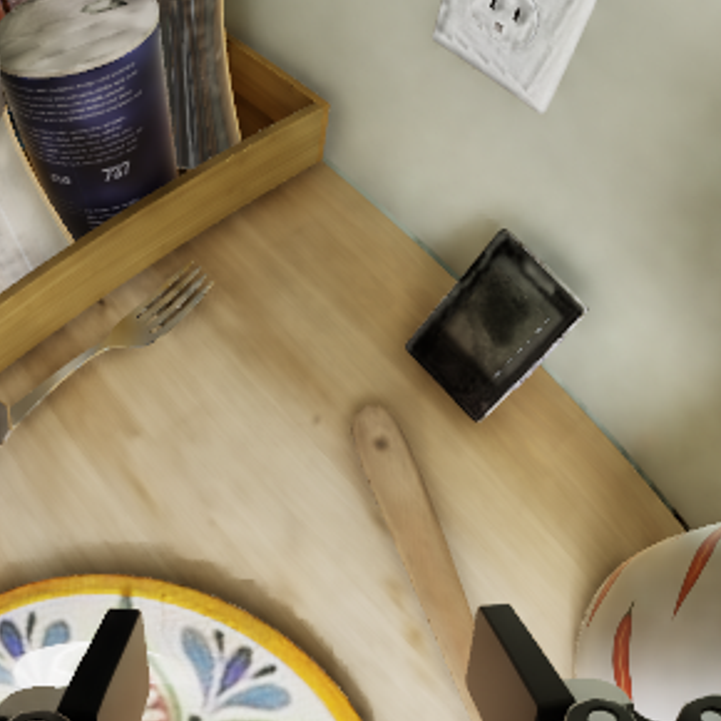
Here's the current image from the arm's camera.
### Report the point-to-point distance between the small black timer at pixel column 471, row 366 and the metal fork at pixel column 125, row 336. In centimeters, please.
about 19.3 cm

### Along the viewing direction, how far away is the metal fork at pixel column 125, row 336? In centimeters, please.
about 33.1 cm

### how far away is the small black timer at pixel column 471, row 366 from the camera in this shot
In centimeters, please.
about 32.8 cm

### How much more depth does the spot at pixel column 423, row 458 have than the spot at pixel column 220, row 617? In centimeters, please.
about 7.0 cm

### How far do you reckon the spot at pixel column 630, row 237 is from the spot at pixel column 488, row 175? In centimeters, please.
about 8.6 cm

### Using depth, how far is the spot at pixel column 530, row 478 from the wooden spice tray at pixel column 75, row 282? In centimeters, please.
about 27.8 cm

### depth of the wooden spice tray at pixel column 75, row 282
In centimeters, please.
about 31.3 cm

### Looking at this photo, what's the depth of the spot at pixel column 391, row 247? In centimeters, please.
about 39.2 cm

